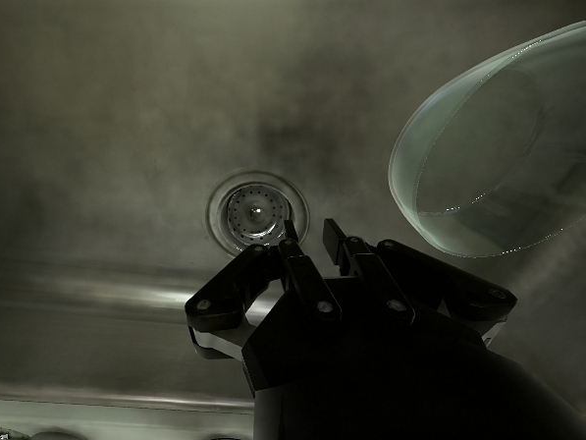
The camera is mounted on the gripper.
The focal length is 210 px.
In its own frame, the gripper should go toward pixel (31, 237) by 312 millimetres to the left and 40 millimetres down.
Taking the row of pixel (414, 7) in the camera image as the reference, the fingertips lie below it.
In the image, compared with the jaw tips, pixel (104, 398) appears lower.
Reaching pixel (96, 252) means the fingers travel 245 millimetres to the left, 62 millimetres down and 69 millimetres forward.
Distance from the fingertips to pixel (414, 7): 176 millimetres.
